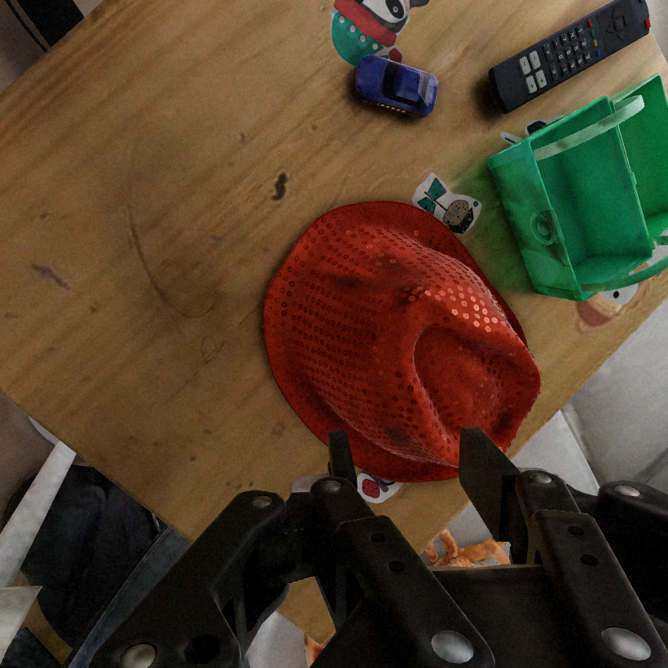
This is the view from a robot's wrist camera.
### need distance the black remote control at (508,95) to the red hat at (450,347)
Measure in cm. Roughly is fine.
22 cm.

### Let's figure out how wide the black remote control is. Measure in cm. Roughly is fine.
4 cm.

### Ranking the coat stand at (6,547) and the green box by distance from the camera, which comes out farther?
The coat stand.

